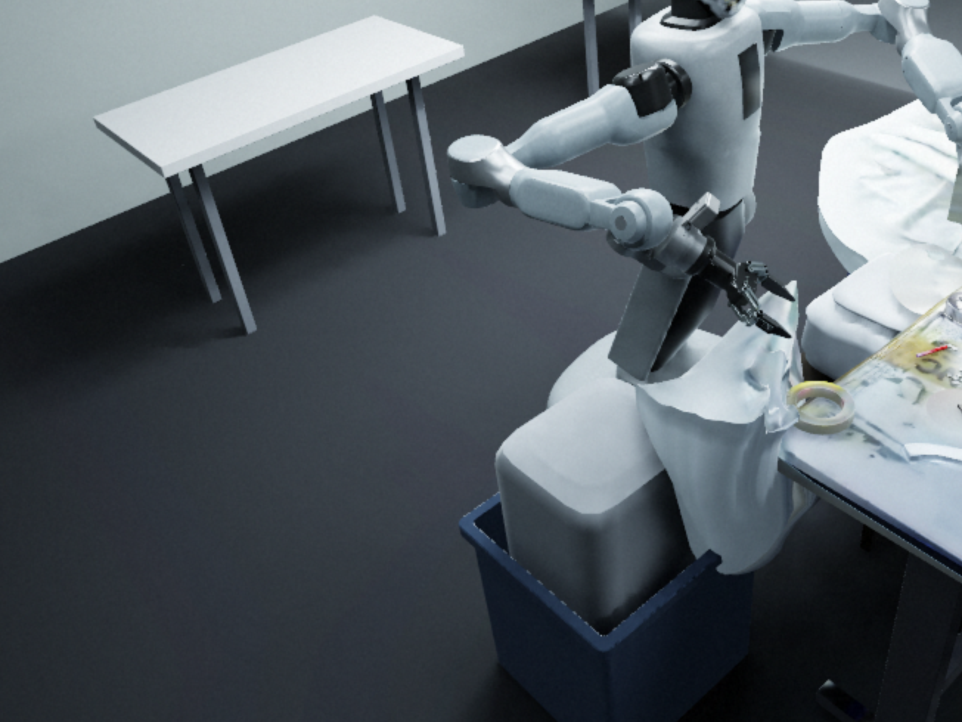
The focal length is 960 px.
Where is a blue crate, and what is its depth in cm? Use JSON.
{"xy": [545, 657], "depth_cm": 191.5}
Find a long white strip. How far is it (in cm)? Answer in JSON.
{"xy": [931, 448], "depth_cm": 155.2}
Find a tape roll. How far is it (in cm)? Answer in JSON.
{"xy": [807, 423], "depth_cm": 160.5}
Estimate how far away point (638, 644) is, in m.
1.744
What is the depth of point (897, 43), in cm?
204.5
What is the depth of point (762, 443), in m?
1.488
